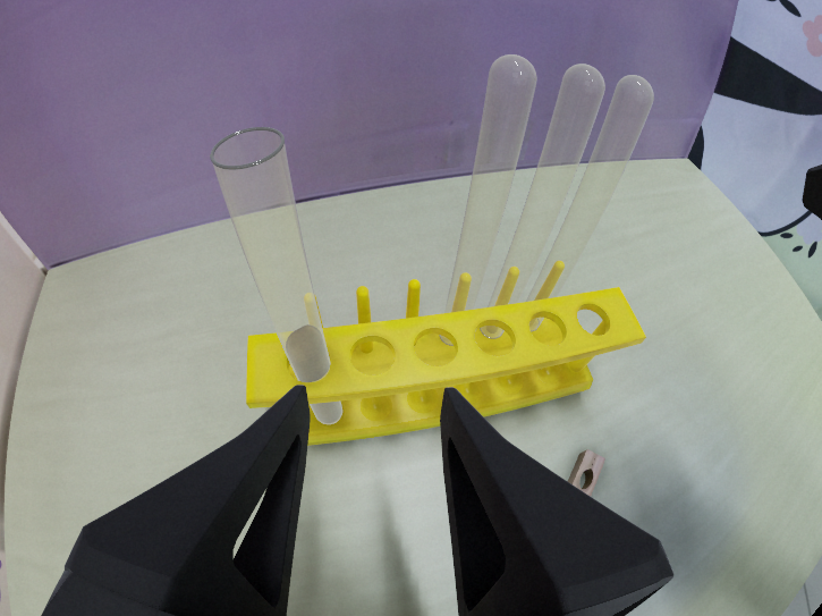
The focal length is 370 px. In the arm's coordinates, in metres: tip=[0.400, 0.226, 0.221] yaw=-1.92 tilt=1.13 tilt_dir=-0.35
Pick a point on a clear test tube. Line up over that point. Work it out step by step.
Clear test tube: at (293, 304)
Going straight down, the gripper lands at: (380, 475)
Offset right in the image ~ -0.028 m
Offset up in the image ~ 0.032 m
Image right, in the arm's axes = (cos(yaw), sin(yaw)) = (cos(-1.92), sin(-1.92)) = (-0.342, -0.940)
Image up, in the arm's axes = (-sin(yaw), cos(yaw)) = (0.940, -0.342)
Move = offset right * image right + offset up * image up = -0.028 * (-0.342, -0.940) + 0.032 * (0.940, -0.342) = (0.040, 0.015) m
Target = tip + move = (0.400, 0.226) + (0.040, 0.015) = (0.440, 0.241) m
Distance to move = sqrt(0.040**2 + 0.015**2) = 0.043 m
Lined up before the move (within 0.02 m)? 0.043 >= 0.02, so no
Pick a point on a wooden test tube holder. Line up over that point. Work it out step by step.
Wooden test tube holder: at (586, 458)
Going straight down, the gripper lands at: (380, 475)
Offset right in the image ~ 0.145 m
Offset up in the image ~ -0.003 m
Image right, in the arm's axes = (cos(yaw), sin(yaw)) = (cos(-1.92), sin(-1.92)) = (-0.342, -0.940)
Image up, in the arm's axes = (-sin(yaw), cos(yaw)) = (0.940, -0.342)
Move = offset right * image right + offset up * image up = 0.145 * (-0.342, -0.940) + (-0.003) * (0.940, -0.342) = (-0.052, -0.135) m
Target = tip + move = (0.400, 0.226) + (-0.052, -0.135) = (0.348, 0.091) m
Distance to move = sqrt((-0.052)**2 + (-0.135)**2) = 0.145 m
Lined up before the move (within 0.02 m)? 0.145 >= 0.02, so no
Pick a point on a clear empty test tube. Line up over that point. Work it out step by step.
Clear empty test tube: at (497, 178)
Going straight down, the gripper lands at: (380, 475)
Offset right in the image ~ 0.052 m
Offset up in the image ~ 0.092 m
Image right, in the arm's axes = (cos(yaw), sin(yaw)) = (cos(-1.92), sin(-1.92)) = (-0.342, -0.940)
Image up, in the arm's axes = (-sin(yaw), cos(yaw)) = (0.940, -0.342)
Move = offset right * image right + offset up * image up = 0.052 * (-0.342, -0.940) + 0.092 * (0.940, -0.342) = (0.069, -0.080) m
Target = tip + move = (0.400, 0.226) + (0.069, -0.080) = (0.469, 0.146) m
Distance to move = sqrt(0.069**2 + (-0.080)**2) = 0.106 m
Lined up before the move (within 0.02 m)? 0.106 >= 0.02, so no
